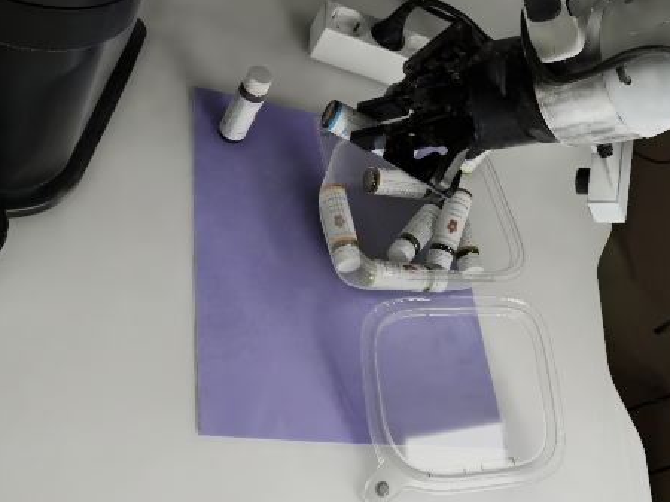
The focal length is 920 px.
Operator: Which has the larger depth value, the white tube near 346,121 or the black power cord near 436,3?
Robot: The black power cord.
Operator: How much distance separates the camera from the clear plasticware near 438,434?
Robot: 71.0 cm.
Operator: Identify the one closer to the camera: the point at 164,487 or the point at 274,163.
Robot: The point at 164,487.
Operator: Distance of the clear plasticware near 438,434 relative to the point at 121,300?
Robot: 26.1 cm.
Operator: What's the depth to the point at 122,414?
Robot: 63.5 cm.
